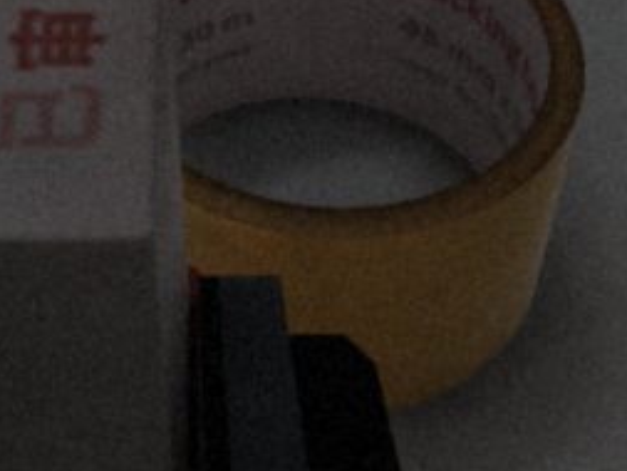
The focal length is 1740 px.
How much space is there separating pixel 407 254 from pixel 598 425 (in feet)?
0.191

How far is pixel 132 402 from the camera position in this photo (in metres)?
0.105

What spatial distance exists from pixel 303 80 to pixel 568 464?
99mm

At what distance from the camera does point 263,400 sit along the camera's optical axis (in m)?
0.121

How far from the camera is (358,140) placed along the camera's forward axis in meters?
0.352

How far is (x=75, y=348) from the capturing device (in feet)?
0.333

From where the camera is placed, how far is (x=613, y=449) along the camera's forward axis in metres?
0.307

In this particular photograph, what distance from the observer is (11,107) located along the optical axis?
0.330ft

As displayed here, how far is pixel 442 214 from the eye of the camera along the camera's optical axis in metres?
0.273

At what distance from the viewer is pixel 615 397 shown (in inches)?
12.37

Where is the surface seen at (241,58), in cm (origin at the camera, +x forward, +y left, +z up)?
(34.6, 1.4, 3.5)

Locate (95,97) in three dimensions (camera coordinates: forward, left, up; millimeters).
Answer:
(101, 13, 8)

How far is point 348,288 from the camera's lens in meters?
0.279

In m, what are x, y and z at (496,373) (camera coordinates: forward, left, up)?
(0.316, -0.033, -0.025)

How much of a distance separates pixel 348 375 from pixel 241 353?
0.033ft

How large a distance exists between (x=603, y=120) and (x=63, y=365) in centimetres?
26.9
